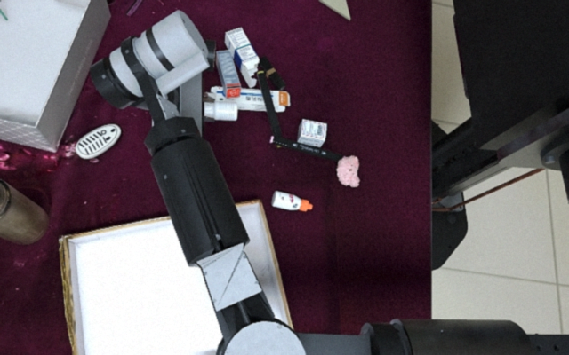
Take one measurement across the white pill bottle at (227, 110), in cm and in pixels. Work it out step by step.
Actual span ≈ 4.2 cm
Endpoints: (213, 110), (237, 110)
Span in pixels = 237 - 213 = 24 px
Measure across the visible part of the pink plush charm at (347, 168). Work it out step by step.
Actual span ≈ 5.1 cm
Endpoints: (347, 157), (348, 184)
Span in pixels = √((348 - 347)² + (184 - 157)²) = 27 px
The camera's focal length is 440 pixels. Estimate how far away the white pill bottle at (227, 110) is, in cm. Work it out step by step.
Depth = focal length · actual span / span in pixels = 440 · 4.2 / 24 = 77.0 cm
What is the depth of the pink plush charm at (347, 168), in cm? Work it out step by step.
Depth = focal length · actual span / span in pixels = 440 · 5.1 / 27 = 83.1 cm
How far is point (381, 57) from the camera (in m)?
0.923
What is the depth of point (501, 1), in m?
0.579
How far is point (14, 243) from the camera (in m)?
0.683
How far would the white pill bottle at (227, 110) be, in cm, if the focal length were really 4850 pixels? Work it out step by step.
Depth = focal length · actual span / span in pixels = 4850 · 4.2 / 24 = 848.8 cm
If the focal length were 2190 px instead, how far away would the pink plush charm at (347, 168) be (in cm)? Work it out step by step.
Depth = focal length · actual span / span in pixels = 2190 · 5.1 / 27 = 413.7 cm
